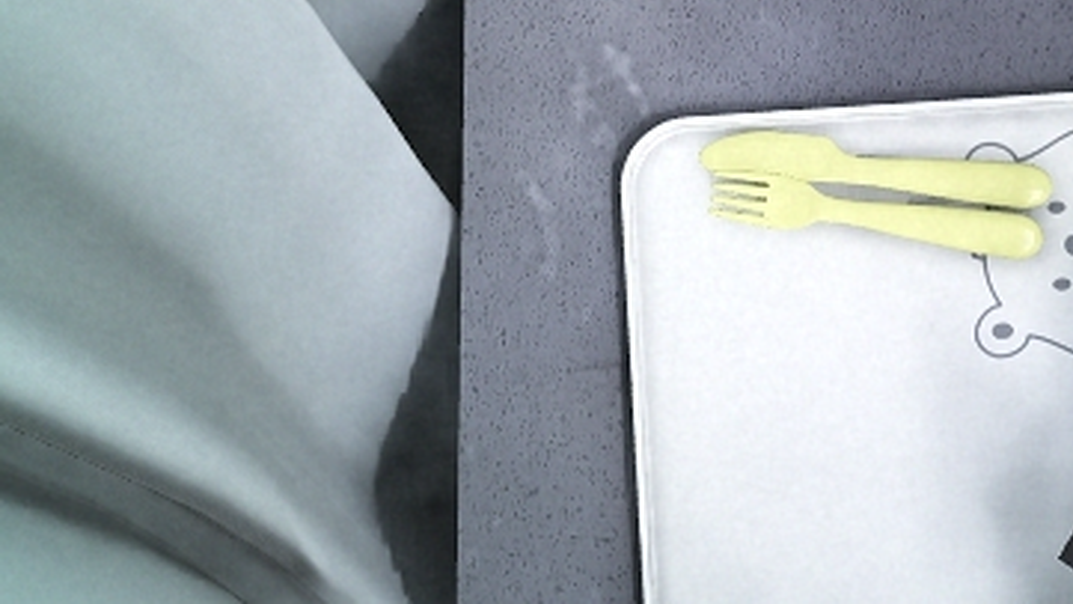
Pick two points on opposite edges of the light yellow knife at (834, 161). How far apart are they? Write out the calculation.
Physical size ≈ 16.3 cm
Endpoints: (704, 146), (1052, 188)
Apparent size = sqrt((1052 - 704)^2 + (188 - 146)^2) = 351 px
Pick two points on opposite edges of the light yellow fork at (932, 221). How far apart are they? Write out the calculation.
Physical size ≈ 12.9 cm
Endpoints: (767, 200), (1042, 235)
Apparent size = sqrt((1042 - 767)^2 + (235 - 200)^2) = 277 px
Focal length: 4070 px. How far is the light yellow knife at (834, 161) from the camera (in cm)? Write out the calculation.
Distance = focal length * physical size / apparent size = 4070 * 16.3 / 351 = 189.0 cm
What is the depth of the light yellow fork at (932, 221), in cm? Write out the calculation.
Distance = focal length * physical size / apparent size = 4070 * 12.9 / 277 = 189.5 cm
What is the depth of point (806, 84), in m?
1.914
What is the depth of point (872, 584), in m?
1.876
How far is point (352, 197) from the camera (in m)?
1.653
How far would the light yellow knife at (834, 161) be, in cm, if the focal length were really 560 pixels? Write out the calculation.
Distance = focal length * physical size / apparent size = 560 * 16.3 / 351 = 26.0 cm
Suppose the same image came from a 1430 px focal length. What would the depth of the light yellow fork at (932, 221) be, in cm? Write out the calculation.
Distance = focal length * physical size / apparent size = 1430 * 12.9 / 277 = 66.6 cm
